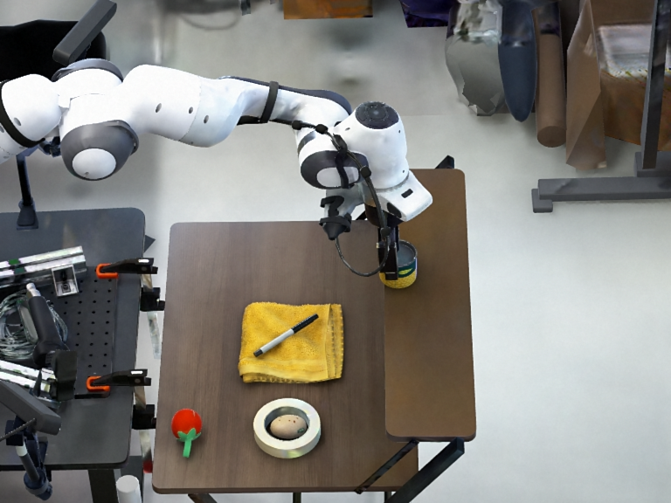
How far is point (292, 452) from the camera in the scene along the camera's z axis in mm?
4025

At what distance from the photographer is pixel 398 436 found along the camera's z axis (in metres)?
3.895

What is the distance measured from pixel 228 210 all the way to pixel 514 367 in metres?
0.791

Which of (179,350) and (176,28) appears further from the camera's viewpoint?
(176,28)

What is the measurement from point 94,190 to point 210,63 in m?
0.500

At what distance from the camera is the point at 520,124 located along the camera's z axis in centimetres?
561.3

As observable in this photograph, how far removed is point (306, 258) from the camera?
4361mm

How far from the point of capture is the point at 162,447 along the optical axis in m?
4.059

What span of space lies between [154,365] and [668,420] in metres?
1.101

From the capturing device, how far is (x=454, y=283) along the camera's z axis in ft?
13.558

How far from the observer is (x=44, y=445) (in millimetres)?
3977

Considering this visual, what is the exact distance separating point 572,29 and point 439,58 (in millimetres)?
345

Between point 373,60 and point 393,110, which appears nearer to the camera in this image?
point 393,110

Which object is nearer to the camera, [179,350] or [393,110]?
[393,110]

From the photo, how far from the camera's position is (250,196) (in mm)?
5471

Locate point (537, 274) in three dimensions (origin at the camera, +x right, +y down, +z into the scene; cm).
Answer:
(44.8, 5.1, 528.0)

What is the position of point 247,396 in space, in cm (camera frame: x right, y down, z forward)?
(-15.2, 25.2, 413.3)
